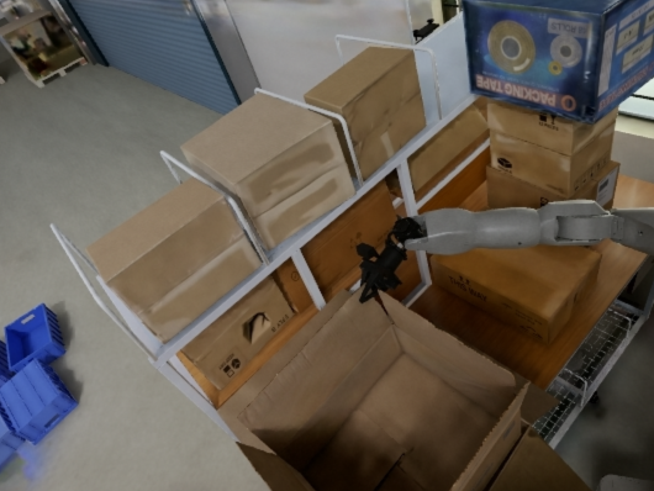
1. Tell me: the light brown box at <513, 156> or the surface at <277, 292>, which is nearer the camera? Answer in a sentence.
Of the light brown box at <513, 156> and the surface at <277, 292>, nearest the camera position is the surface at <277, 292>.
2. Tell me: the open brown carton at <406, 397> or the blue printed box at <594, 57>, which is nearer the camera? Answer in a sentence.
Of the open brown carton at <406, 397> and the blue printed box at <594, 57>, nearest the camera position is the blue printed box.
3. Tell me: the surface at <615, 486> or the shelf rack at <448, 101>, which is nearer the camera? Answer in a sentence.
Of the surface at <615, 486> and the shelf rack at <448, 101>, nearest the camera position is the shelf rack at <448, 101>.
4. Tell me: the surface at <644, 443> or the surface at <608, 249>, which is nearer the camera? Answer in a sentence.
Of the surface at <644, 443> and the surface at <608, 249>, nearest the camera position is the surface at <608, 249>.
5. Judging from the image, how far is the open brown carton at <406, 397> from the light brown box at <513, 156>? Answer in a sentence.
The estimated distance from the light brown box at <513, 156> to the open brown carton at <406, 397> is 0.88 m.
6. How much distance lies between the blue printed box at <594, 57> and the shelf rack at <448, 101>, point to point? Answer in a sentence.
The distance of the blue printed box at <594, 57> from the shelf rack at <448, 101> is about 0.47 m.
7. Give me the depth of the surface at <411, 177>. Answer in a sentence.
Looking through the camera, the surface at <411, 177> is about 1.46 m away.
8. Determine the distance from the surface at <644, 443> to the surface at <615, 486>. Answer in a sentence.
From the surface at <644, 443> to the surface at <615, 486> it is 0.41 m.
